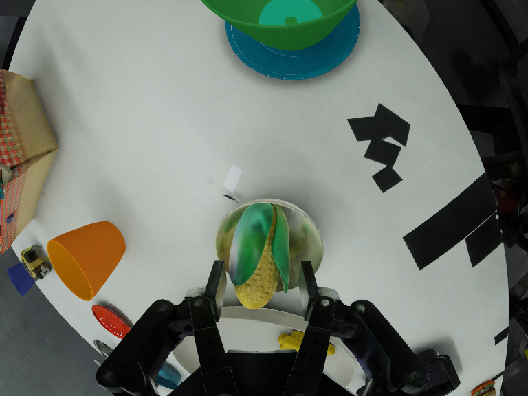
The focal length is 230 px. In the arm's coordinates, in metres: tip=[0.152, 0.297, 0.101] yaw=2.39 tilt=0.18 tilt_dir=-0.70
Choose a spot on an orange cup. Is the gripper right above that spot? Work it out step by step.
Orange cup: pixel (91, 250)
Spot straight below the gripper: (269, 245)
Offset right in the image ≈ -0.173 m
Offset up in the image ≈ -0.011 m
Image right, in the arm's axes = (cos(yaw), sin(yaw)) = (cos(2.39), sin(2.39)) = (-0.731, 0.683)
Image up, in the arm's axes = (-sin(yaw), cos(yaw)) = (-0.683, -0.731)
Move = offset right × image right + offset up × image up = -0.173 × (-0.731, 0.683) + (-0.011) × (-0.683, -0.731) = (0.134, -0.110) m
Goal = tip + move = (0.152, 0.297) + (0.134, -0.110) = (0.286, 0.187) m
Distance to move = √(0.134² + (-0.110)²) = 0.173 m
Lined up (within 0.02 m)? 0.173 ≥ 0.02, so no
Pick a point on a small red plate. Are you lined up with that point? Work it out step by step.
Small red plate: pixel (119, 329)
Spot straight below the gripper: (269, 245)
Offset right in the image ≈ -0.294 m
Offset up in the image ≈ -0.256 m
Image right, in the arm's axes = (cos(yaw), sin(yaw)) = (cos(2.39), sin(2.39)) = (-0.731, 0.683)
Image up, in the arm's axes = (-sin(yaw), cos(yaw)) = (-0.683, -0.731)
Move = offset right × image right + offset up × image up = -0.294 × (-0.731, 0.683) + (-0.256) × (-0.683, -0.731) = (0.390, -0.014) m
Goal = tip + move = (0.152, 0.297) + (0.390, -0.014) = (0.542, 0.283) m
Distance to move = √(0.390² + (-0.014)²) = 0.390 m
Lined up (within 0.02 m)? 0.390 ≥ 0.02, so no
